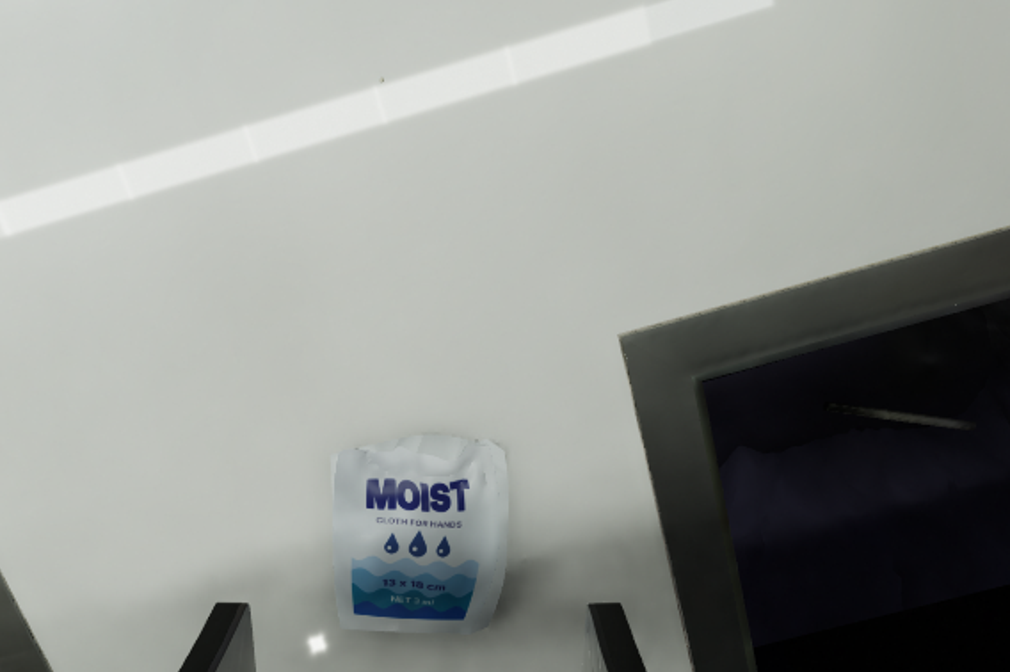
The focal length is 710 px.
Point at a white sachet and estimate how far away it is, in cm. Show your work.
Position in the image: (424, 500)
Edges: (332, 535), (508, 535)
Size in pixels = 508 - 332 = 176 px
Real size ~ 4.8 cm
Depth = focal length * real size / size in pixels = 710 * 4.8 / 176 = 19.4 cm
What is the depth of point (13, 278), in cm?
17.5
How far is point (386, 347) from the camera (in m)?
0.18
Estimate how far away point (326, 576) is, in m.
0.20
